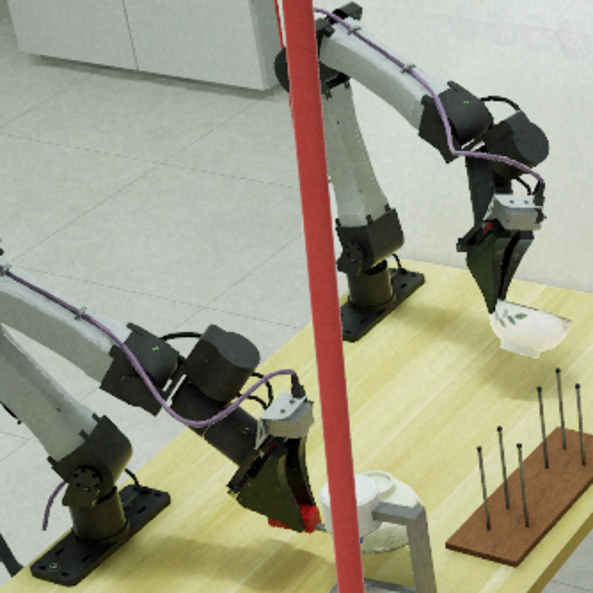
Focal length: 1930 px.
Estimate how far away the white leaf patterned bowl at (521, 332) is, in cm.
256.5
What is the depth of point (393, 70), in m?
2.530
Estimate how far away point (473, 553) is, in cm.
229.8
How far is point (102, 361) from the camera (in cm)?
219.5
